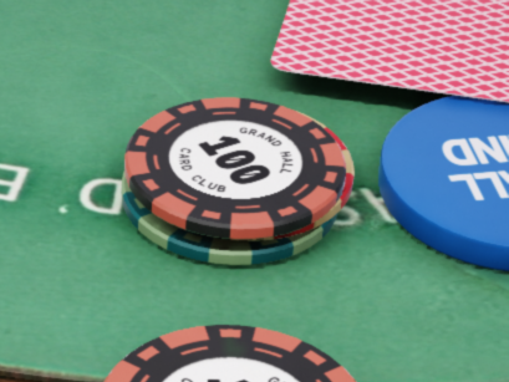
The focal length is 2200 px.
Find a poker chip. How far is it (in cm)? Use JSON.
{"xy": [224, 148], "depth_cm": 39.7}
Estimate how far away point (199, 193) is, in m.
0.39
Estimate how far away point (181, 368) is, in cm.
32.3
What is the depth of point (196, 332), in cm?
32.9
